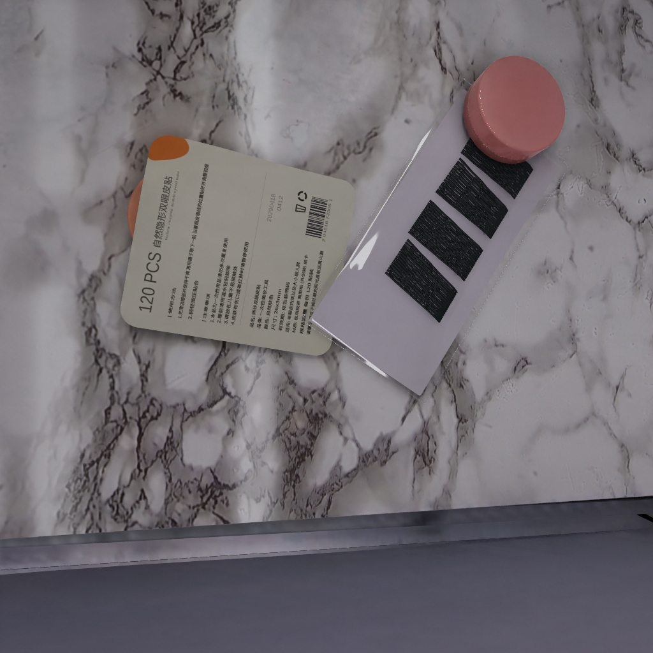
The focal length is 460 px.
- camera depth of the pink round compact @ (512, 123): 25.8 centimeters.
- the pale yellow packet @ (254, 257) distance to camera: 24.7 centimeters.
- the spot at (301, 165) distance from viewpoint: 25.7 centimeters.
